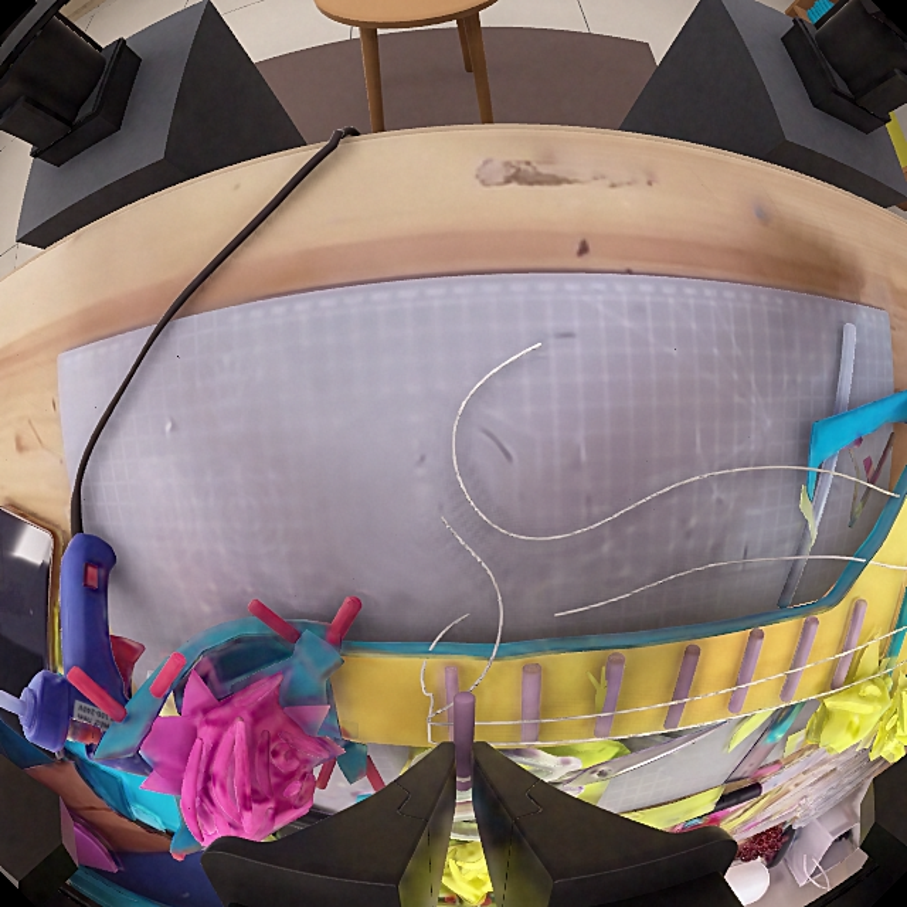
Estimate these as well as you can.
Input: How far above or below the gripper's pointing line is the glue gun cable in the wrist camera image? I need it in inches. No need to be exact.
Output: Up by 8 in.
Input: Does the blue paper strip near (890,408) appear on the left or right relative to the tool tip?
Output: Right.
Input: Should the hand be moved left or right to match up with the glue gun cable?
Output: Left.
